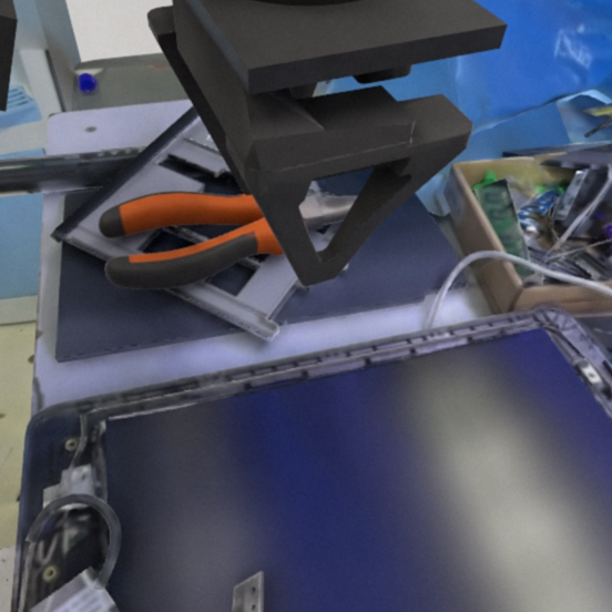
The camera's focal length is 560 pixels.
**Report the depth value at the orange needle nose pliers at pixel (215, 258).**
279 millimeters

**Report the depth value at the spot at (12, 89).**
897 millimeters

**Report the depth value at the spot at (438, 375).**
255 millimeters

